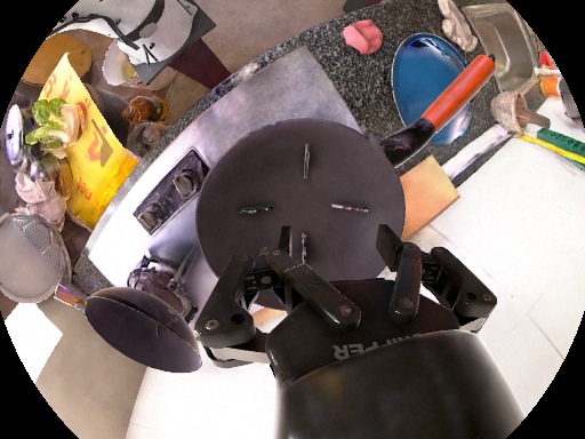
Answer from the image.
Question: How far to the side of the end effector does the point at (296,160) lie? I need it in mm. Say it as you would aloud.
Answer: Left by thirty-two millimetres

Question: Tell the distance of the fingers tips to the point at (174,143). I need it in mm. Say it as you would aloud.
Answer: Three hundred twenty millimetres

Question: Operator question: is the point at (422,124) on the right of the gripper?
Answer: Yes

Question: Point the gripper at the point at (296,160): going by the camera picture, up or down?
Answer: Up

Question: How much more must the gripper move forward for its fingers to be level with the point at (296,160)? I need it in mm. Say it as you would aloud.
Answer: One hundred fifty-two millimetres

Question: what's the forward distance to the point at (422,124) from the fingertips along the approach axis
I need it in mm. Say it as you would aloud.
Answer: Sixty-five millimetres

